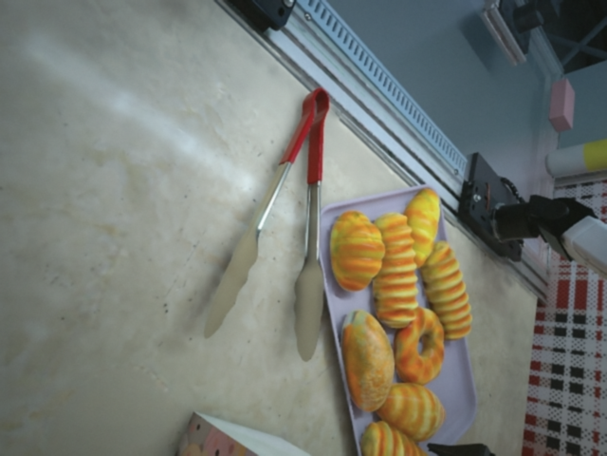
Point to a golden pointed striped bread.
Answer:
(424, 411)

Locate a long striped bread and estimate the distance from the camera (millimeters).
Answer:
[457,324], 555 millimeters

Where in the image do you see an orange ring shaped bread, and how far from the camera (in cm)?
(417, 367), 50.7 cm

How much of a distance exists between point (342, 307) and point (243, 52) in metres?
0.305

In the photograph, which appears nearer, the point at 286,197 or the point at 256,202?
the point at 256,202

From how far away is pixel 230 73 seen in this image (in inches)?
15.46

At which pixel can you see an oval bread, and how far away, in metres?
(367,376), 0.421 metres

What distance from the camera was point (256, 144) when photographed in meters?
0.405

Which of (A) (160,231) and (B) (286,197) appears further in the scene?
(B) (286,197)

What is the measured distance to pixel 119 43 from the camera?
325mm

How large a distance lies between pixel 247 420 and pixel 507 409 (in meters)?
0.564

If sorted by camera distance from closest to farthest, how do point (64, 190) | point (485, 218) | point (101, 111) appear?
point (64, 190) → point (101, 111) → point (485, 218)

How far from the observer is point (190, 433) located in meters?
0.324

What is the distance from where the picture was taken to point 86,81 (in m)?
0.306

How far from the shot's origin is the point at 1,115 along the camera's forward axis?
0.269 metres

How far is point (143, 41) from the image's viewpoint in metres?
0.338

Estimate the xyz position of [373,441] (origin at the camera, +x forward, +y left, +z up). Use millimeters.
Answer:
(442, -80, -245)

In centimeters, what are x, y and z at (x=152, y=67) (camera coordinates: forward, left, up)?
(34.1, 13.4, 14.2)

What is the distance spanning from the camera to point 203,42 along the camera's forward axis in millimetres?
375

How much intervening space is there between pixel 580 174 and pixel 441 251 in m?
0.618

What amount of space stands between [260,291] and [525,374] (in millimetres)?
655
